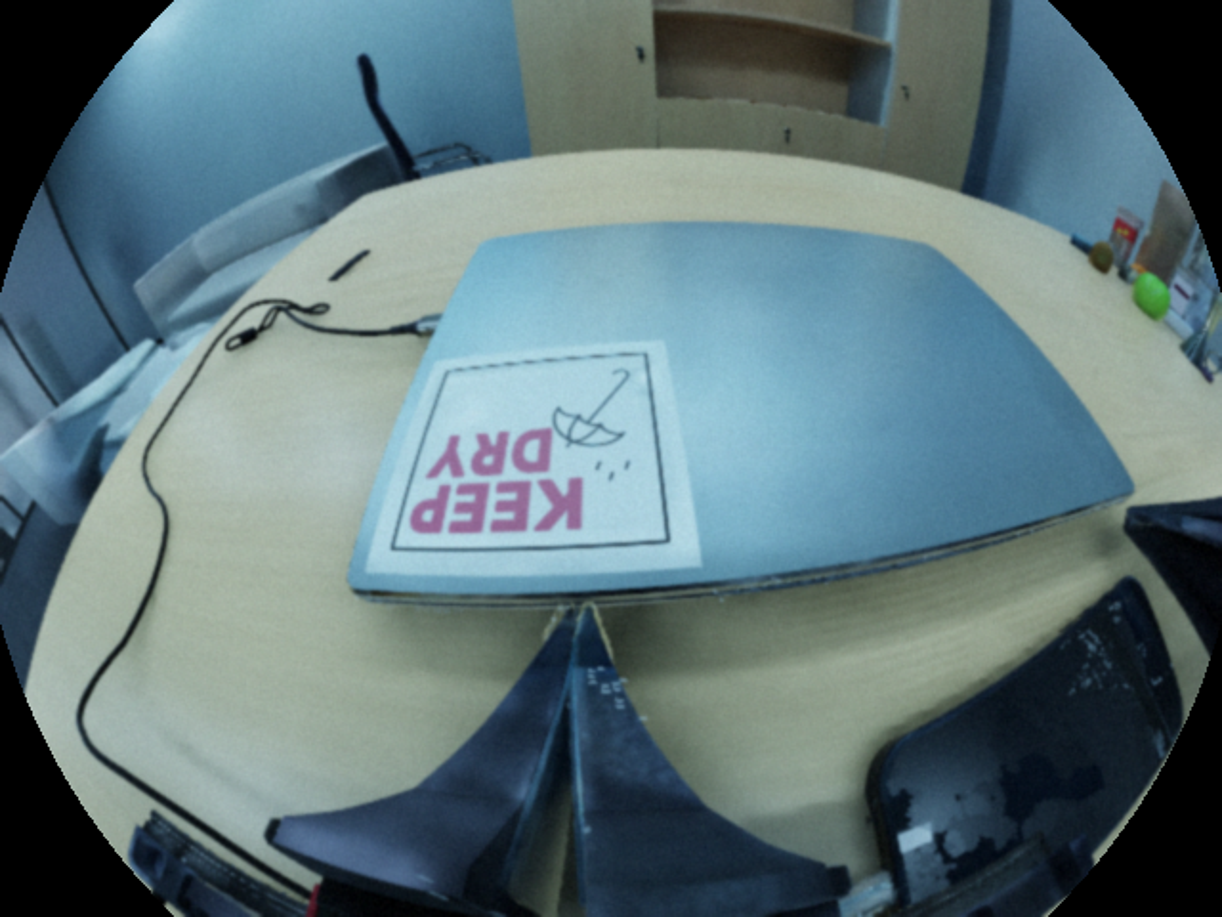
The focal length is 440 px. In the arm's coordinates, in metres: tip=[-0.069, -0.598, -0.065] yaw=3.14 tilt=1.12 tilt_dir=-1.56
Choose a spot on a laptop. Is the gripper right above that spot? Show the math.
Laptop: at (783, 348)
Spot straight below the gripper: (583, 635)
Error right in the image ≈ 0.077 m
Error up in the image ≈ 0.094 m
Image right, in the arm's axes = (cos(yaw), sin(yaw)) = (cos(3.14), sin(3.14)) = (-1.000, 0.002)
Image up, in the arm's axes = (-sin(yaw), cos(yaw)) = (-0.002, -1.000)
Move = error right × image right + error up × image up = 0.077 × (-1.000, 0.002) + 0.094 × (-0.002, -1.000) = (-0.077, -0.094) m
Target = tip + move = (-0.069, -0.598) + (-0.077, -0.094) = (-0.146, -0.692) m
Length of the move = √((-0.077)² + (-0.094)²) = 0.122 m
Lined up (within 0.02 m)? 0.122 ≥ 0.02, so no
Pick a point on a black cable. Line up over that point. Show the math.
Black cable: at (243, 335)
Spot straight below the gripper: (583, 635)
Error right in the image ≈ -0.269 m
Error up in the image ≈ 0.198 m
Image right, in the arm's axes = (cos(yaw), sin(yaw)) = (cos(3.14), sin(3.14)) = (-1.000, 0.002)
Image up, in the arm's axes = (-sin(yaw), cos(yaw)) = (-0.002, -1.000)
Move = error right × image right + error up × image up = -0.269 × (-1.000, 0.002) + 0.198 × (-0.002, -1.000) = (0.269, -0.199) m
Target = tip + move = (-0.069, -0.598) + (0.269, -0.199) = (0.200, -0.797) m
Length of the move = √(0.269² + (-0.199)²) = 0.335 m
Lined up already (within 0.02 m)? 0.335 ≥ 0.02, so no
